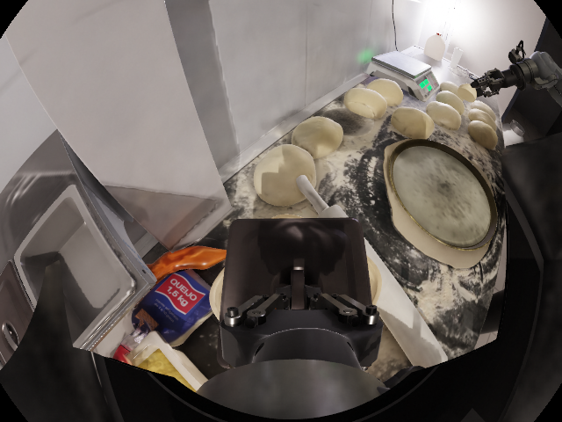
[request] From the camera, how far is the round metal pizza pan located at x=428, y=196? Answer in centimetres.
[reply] Depth: 54.9 cm.
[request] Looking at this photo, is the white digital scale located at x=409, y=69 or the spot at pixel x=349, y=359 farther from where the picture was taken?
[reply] It's the white digital scale located at x=409, y=69.
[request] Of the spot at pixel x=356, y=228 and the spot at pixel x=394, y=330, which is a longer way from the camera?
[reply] The spot at pixel x=394, y=330, by depth.
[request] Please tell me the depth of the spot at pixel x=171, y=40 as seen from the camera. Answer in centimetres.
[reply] Roughly 20.9 cm.
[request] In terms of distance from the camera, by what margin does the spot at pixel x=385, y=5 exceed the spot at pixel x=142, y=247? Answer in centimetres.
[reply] Close to 21.9 cm.
